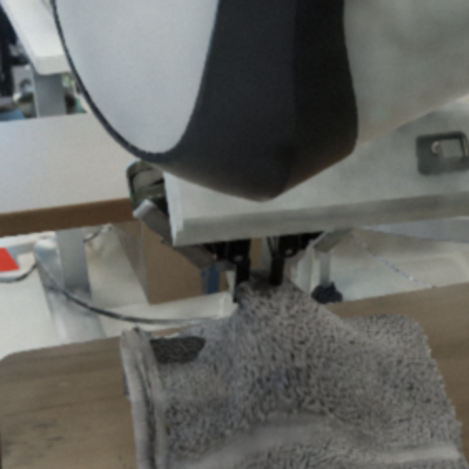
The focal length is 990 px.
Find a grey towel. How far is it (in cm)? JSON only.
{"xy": [351, 421], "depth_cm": 52.0}
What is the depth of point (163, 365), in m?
0.53
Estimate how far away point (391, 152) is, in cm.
36.2
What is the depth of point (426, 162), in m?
0.37
